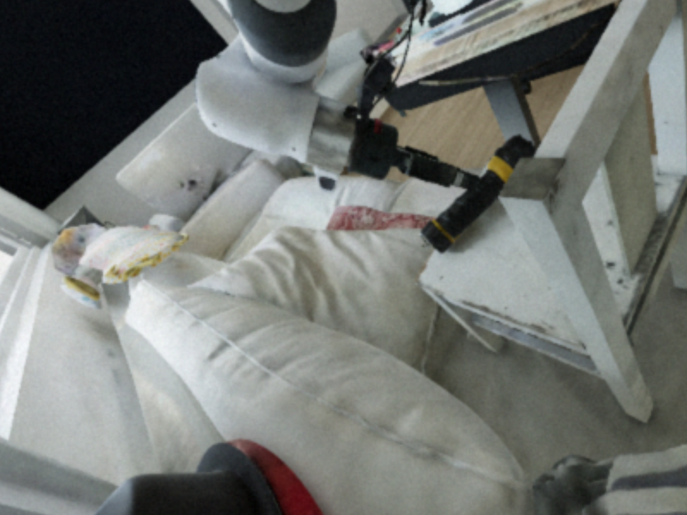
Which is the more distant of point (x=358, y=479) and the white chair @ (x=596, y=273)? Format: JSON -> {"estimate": "point (x=358, y=479)"}
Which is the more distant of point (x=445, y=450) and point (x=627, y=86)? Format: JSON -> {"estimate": "point (x=445, y=450)"}
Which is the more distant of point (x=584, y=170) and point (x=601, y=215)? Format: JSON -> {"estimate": "point (x=601, y=215)"}
